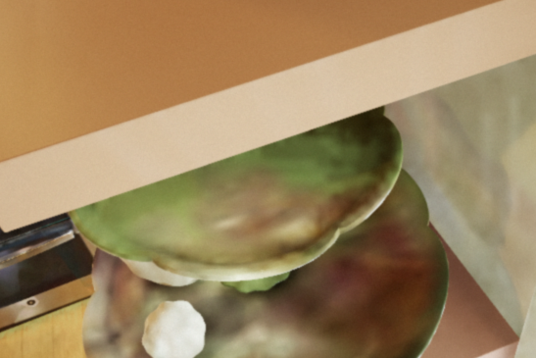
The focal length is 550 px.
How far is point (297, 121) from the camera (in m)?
0.25
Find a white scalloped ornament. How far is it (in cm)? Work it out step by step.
Position in the image: (172, 342)
Edges: (150, 355), (197, 312)
Size in pixels = √((197 - 150)² + (355 - 312)²) = 64 px
Actual size ≈ 4.4 cm
Distance = focal length · actual size / size in pixels = 550 · 4.4 / 64 = 37.8 cm
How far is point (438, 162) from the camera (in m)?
0.54
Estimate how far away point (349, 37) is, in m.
0.24
